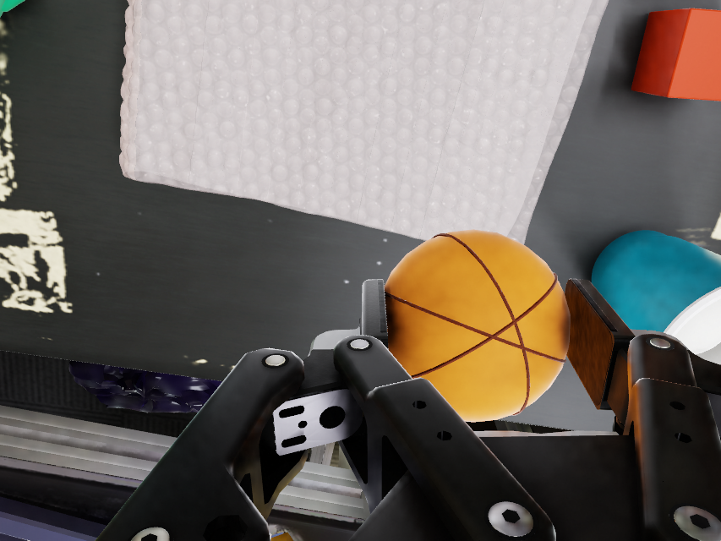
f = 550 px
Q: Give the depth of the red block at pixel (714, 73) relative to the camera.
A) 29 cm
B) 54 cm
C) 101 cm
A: A) 29 cm
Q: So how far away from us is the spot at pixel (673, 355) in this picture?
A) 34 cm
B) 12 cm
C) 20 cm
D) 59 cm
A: B) 12 cm
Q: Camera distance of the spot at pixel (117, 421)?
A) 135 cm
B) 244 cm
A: A) 135 cm
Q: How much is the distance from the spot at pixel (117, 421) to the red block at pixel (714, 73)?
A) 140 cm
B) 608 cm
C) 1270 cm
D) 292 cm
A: A) 140 cm
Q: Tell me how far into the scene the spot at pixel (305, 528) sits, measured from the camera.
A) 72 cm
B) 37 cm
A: B) 37 cm
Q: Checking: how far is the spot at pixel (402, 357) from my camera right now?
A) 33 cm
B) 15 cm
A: B) 15 cm
